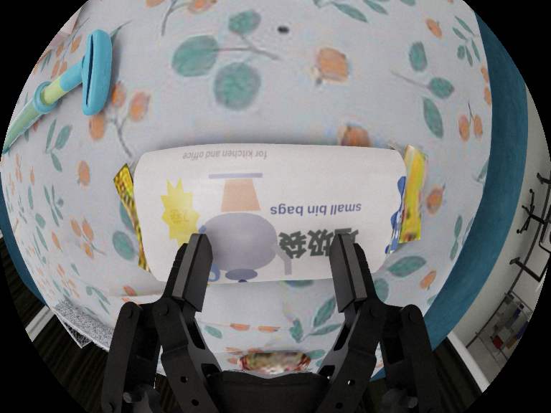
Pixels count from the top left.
What's the spatial distance between the wire mesh basket at (93, 320) and the spot at pixel (293, 221)? [centimetres] About 38.0 centimetres
Tell me by how much the wire mesh basket at (93, 320) is farther from the camera than the spot at pixel (293, 221). [centimetres] About 7.9 centimetres
Tell me by how much the spot at pixel (262, 199) is farther from the camera than the spot at pixel (348, 343). [centimetres] About 4.3 centimetres
What's the spatial distance between the spot at pixel (348, 343) and the spot at pixel (302, 224)? [centimetres] About 6.4 centimetres
distance camera the spot at pixel (305, 266)
[centimetres] About 11.0 centimetres
Tell me the distance between the spot at pixel (324, 173) and the spot at pixel (234, 237). [centimetres] About 6.0 centimetres
If I'm looking through this camera, how far away is the spot at pixel (302, 224)? [centimetres] About 10.2 centimetres
